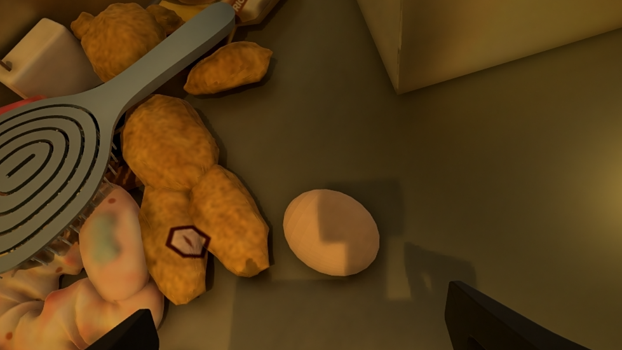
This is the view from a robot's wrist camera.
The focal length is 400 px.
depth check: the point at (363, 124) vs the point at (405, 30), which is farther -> the point at (363, 124)
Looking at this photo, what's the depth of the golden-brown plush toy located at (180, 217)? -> 238 mm
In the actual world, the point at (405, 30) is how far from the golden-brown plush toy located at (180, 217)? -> 170 mm
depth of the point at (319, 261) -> 218 mm
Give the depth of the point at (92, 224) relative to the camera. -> 237 mm
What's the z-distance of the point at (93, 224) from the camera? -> 236 mm
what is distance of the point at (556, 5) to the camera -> 246 mm
